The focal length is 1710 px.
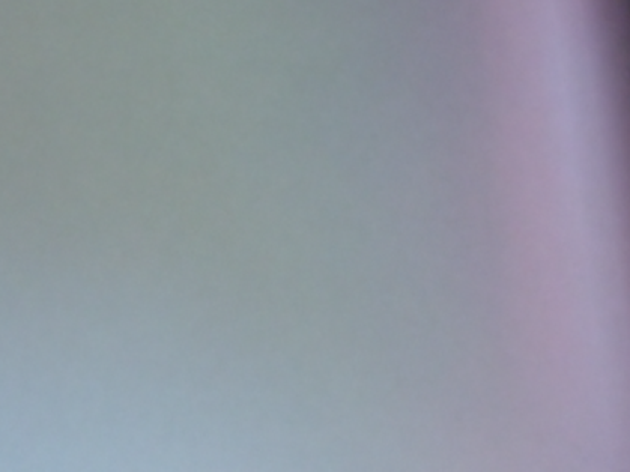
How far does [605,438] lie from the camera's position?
4.24 inches

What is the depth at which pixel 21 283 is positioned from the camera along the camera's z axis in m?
0.114

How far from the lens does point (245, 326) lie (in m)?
0.112

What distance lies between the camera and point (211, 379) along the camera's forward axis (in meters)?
0.110

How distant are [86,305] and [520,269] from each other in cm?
2.9

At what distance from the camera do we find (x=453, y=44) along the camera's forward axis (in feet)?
0.419

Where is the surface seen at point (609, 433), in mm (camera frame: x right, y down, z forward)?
(18, 12, 108)

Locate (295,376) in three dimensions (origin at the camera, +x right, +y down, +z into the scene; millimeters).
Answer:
(-1, 9, 110)

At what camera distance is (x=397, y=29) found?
129 mm

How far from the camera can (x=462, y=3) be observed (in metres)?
0.130

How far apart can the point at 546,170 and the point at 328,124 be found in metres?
0.016

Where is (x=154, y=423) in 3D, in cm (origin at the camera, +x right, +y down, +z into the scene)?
(-1.0, 1.2, 10.8)

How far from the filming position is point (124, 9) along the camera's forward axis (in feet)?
0.425

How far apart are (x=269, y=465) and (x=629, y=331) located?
0.025 m

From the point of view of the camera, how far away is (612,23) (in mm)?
130
